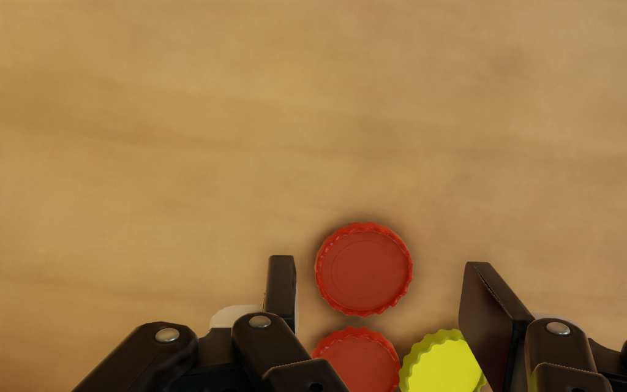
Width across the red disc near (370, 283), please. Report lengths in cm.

roughly 3.1 centimetres

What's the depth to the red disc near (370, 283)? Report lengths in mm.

It's roughly 189 millimetres from the lens.

